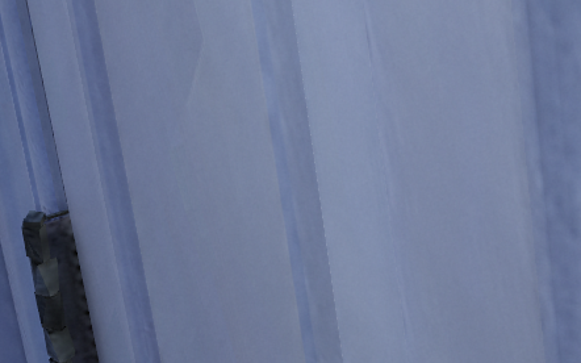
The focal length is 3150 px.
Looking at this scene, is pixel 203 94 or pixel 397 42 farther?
pixel 203 94

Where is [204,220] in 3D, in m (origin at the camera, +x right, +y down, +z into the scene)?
(-0.029, 0.013, 1.044)

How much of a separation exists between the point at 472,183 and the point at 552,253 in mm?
31

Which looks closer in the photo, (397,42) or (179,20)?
(397,42)

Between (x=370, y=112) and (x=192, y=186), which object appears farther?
(x=192, y=186)

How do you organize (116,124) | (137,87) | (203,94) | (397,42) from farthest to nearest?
(116,124), (137,87), (203,94), (397,42)

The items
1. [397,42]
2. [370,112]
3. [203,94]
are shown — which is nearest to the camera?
[397,42]

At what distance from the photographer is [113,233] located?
4.014 ft

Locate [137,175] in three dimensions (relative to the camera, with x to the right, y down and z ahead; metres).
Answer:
(-0.055, -0.002, 1.137)

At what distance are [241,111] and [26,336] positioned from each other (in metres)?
0.491

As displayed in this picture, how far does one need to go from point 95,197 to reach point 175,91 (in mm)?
217

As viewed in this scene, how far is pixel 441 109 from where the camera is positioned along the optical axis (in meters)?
0.730

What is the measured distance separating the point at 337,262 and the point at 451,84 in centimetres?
16.5

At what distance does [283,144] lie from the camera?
2.990 feet

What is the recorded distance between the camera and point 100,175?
1.209 metres

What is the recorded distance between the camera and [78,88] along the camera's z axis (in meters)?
1.197

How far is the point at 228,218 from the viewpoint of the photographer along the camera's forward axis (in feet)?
3.300

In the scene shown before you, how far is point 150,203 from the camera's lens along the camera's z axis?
44.45 inches

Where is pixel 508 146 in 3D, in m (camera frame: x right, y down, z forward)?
(0.049, -0.008, 0.704)

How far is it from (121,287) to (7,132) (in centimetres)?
11.7

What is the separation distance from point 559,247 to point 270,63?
205 millimetres

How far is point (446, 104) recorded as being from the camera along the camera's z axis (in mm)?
726

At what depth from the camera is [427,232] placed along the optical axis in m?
0.765
